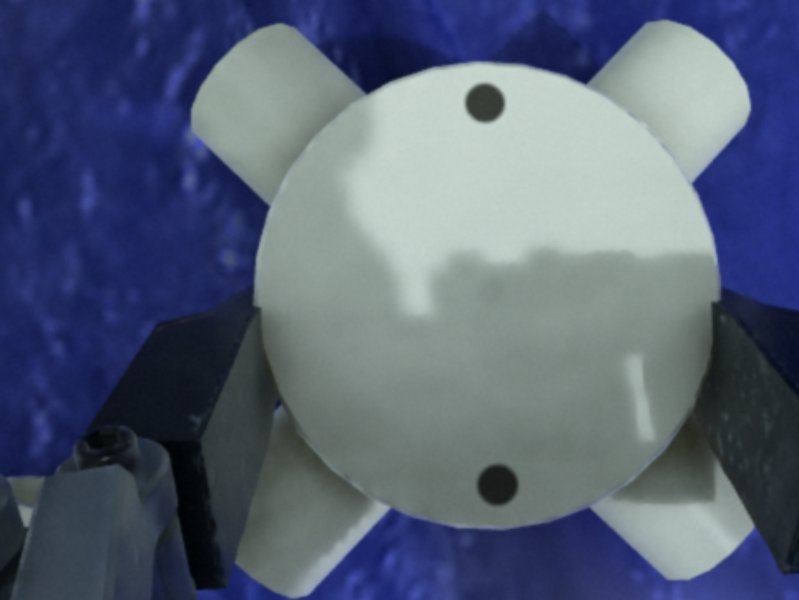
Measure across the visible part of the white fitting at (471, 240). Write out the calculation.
True size ≈ 6.5 cm
Opposite edges: (470, 63), (474, 528)
Apparent size = √((474 − 470)² + (528 − 63)²) = 465 px
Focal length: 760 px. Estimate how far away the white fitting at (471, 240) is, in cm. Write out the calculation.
Distance = focal length × true size / apparent size = 760 × 6.5 / 465 = 10.6 cm
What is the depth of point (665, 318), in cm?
10.7
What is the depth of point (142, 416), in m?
0.079
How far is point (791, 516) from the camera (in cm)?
8.5
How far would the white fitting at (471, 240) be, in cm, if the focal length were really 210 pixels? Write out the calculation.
Distance = focal length × true size / apparent size = 210 × 6.5 / 465 = 2.9 cm
